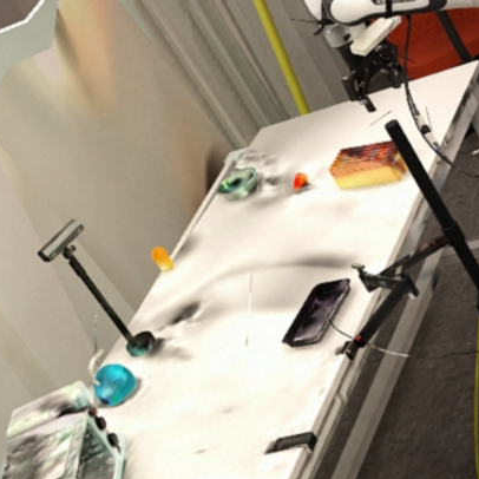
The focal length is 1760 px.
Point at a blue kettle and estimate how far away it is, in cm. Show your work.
Pixel: (105, 384)
Edge pixels: (94, 392), (121, 365)
Size in pixels = √((121 − 94)² + (392 − 365)²) = 38 px
Real size ≈ 10.2 cm
Distance = focal length × real size / size in pixels = 1760 × 10.2 / 38 = 472.4 cm
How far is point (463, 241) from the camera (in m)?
4.100
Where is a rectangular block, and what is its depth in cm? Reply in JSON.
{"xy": [373, 155], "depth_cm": 487.4}
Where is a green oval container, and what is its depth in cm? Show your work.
Pixel: (241, 188)
Edge pixels: (222, 195), (255, 173)
Size in pixels = √((255 − 222)² + (195 − 173)²) = 40 px
Real size ≈ 12.0 cm
Distance = focal length × real size / size in pixels = 1760 × 12.0 / 40 = 528.0 cm
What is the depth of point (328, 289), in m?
4.538
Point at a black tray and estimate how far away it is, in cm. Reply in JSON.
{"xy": [306, 334], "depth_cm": 443.0}
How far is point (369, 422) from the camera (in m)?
5.055
